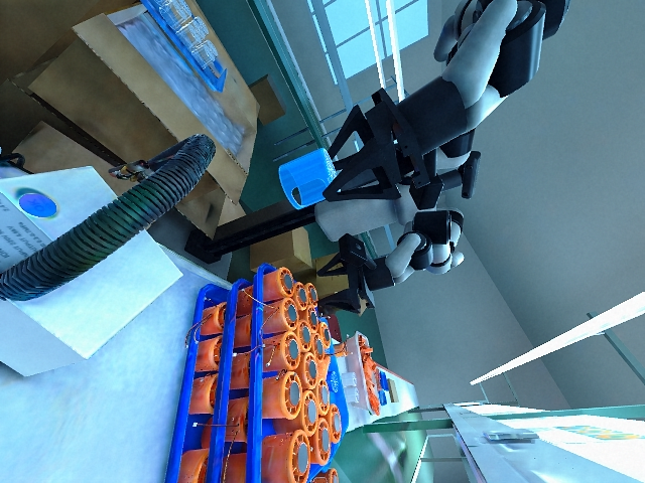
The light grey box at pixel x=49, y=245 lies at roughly 15.2 centimetres from the camera.
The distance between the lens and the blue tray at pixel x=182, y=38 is 73.7 centimetres.
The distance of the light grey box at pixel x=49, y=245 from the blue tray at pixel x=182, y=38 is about 94.9 centimetres.
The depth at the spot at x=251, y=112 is 107.1 centimetres.
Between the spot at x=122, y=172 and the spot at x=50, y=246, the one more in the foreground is the spot at x=50, y=246.
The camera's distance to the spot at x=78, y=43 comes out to 54.3 centimetres.
